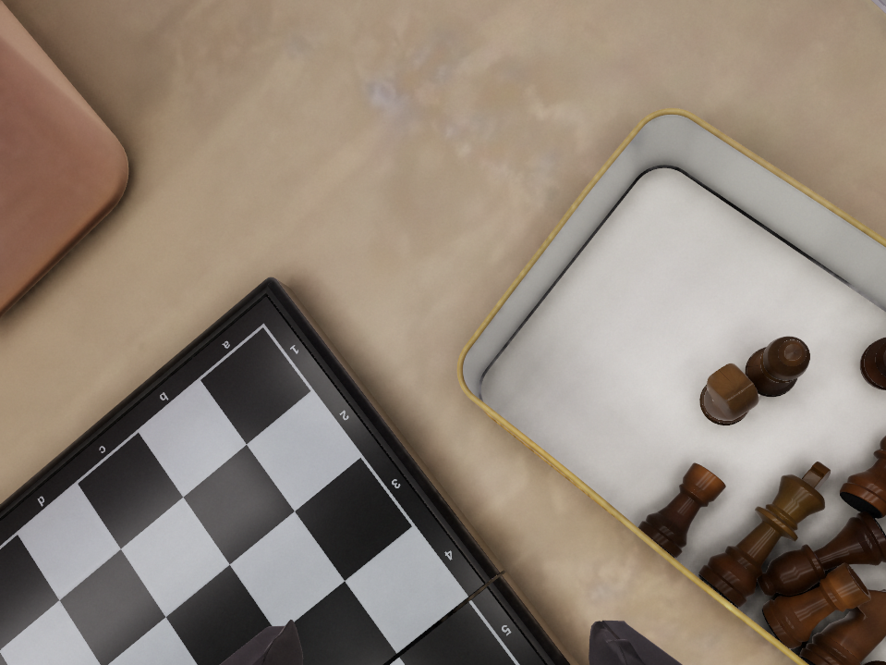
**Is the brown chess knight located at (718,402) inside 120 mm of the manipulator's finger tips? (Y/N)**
N

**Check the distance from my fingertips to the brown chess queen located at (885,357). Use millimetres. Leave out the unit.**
195

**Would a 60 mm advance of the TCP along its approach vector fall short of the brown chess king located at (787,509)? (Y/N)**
Y

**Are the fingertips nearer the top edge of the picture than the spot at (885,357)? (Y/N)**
N

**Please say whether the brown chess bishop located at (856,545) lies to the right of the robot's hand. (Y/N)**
Y

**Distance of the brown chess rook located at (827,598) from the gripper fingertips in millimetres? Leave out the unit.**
171

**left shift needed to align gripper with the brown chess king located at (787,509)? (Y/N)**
N

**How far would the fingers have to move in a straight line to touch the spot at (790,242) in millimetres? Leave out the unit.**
214

